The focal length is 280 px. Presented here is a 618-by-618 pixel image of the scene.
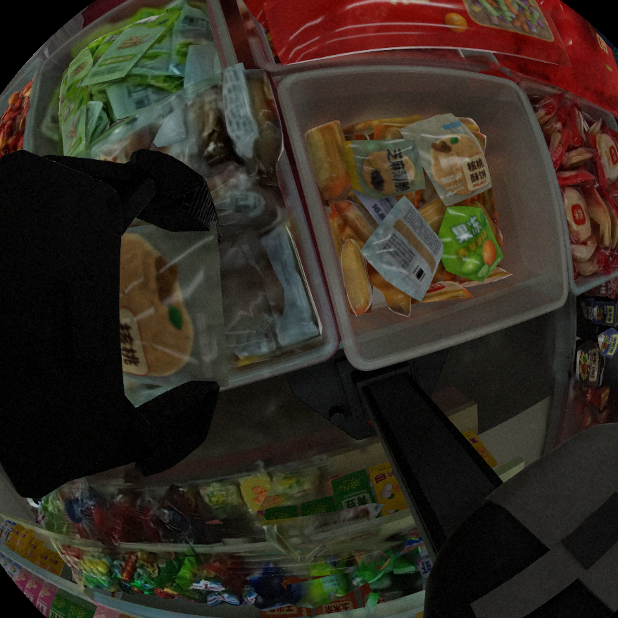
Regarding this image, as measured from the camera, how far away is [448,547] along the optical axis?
115 millimetres

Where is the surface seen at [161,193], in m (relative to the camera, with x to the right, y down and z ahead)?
(-0.065, -0.051, 0.103)

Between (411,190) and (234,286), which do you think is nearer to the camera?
(234,286)

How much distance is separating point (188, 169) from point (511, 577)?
260 mm

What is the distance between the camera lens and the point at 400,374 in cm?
75.7

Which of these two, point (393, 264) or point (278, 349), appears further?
point (393, 264)

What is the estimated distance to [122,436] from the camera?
66mm

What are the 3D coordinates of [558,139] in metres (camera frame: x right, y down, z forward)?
(0.315, -0.233, 0.207)

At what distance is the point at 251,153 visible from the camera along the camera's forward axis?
186mm

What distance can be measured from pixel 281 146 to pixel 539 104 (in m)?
0.354

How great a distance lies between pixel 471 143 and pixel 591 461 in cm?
34.4

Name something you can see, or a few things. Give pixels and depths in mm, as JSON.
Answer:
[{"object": "green snack packet", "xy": [471, 234], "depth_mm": 298}, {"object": "cracker packet", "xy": [599, 222], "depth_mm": 212}, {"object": "plastic snack packet", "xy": [295, 303], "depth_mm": 227}]

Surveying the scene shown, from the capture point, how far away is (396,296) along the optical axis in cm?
31.2

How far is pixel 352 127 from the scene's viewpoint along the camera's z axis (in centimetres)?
29.4

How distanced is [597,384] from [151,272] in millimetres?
1769

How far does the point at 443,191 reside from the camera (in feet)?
0.943

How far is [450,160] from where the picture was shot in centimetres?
26.7
